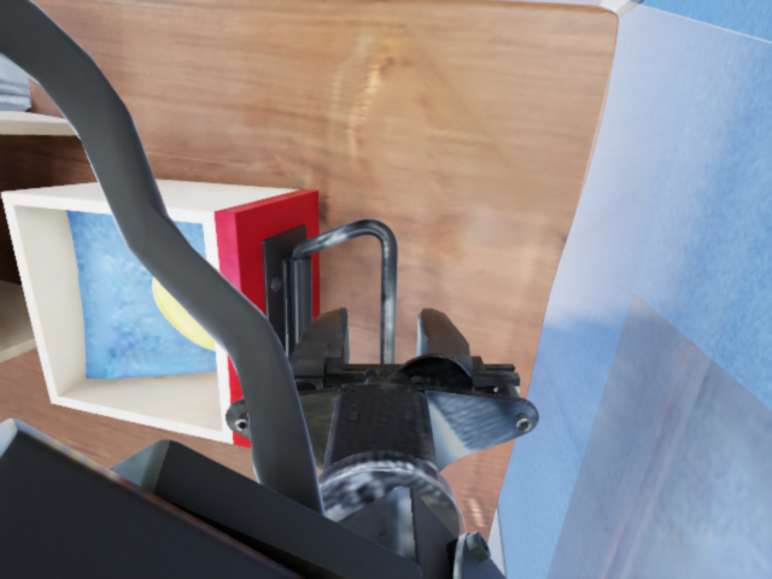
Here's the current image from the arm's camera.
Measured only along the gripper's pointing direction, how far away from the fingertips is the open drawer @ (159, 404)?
approximately 18 mm
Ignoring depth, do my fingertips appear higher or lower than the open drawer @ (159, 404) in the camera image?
higher
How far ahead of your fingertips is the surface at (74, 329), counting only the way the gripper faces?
approximately 39 mm
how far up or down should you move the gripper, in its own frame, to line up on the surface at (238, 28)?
up by 140 mm
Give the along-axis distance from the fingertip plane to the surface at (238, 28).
approximately 89 mm
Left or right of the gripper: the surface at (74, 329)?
left
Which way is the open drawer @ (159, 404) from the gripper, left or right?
left
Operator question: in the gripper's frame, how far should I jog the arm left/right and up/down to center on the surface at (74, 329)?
left by 171 mm and down by 17 mm
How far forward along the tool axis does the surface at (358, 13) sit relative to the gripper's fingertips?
approximately 72 mm
